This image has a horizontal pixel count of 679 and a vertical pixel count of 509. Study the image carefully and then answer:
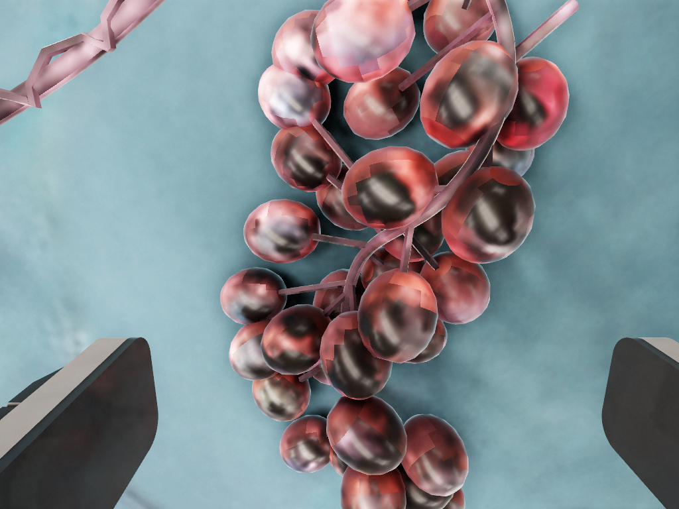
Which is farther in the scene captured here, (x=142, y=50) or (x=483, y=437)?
(x=483, y=437)

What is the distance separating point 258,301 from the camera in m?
0.11

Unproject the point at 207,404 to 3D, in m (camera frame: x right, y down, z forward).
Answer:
(-0.042, 0.047, 0.134)

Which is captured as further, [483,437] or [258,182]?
[483,437]

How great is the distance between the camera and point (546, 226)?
0.382 feet

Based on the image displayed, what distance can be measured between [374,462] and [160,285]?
0.08 meters

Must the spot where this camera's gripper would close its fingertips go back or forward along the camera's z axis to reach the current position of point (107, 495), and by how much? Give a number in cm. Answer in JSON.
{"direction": "back", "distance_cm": 2.2}

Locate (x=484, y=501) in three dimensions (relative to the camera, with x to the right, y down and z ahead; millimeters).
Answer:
(49, 84, 144)

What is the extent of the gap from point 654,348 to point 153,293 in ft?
0.39

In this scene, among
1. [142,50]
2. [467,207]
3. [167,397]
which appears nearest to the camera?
[467,207]

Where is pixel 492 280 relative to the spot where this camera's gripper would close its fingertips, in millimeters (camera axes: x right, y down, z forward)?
(36, -15, 35)

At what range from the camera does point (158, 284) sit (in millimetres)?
122

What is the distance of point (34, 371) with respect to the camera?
0.13 m

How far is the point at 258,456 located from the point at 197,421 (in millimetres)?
23

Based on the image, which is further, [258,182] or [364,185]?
[258,182]

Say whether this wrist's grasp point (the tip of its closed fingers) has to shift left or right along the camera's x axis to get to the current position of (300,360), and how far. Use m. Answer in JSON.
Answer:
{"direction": "left", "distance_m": 0.017}

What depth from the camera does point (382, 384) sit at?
9.0cm

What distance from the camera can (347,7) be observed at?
0.233 feet

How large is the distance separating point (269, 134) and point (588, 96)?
0.08m

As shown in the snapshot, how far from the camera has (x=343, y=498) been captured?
0.332 feet

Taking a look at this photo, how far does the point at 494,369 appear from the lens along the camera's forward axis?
0.13m

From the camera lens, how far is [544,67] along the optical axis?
0.08 meters

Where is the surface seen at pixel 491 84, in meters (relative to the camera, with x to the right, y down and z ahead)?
(0.025, -0.028, 0.070)

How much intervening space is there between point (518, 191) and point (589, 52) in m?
0.06

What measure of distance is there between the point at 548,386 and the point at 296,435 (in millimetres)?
78

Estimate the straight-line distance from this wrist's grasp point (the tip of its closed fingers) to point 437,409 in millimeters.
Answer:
59

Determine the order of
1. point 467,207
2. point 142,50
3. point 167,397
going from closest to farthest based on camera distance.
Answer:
point 467,207, point 142,50, point 167,397
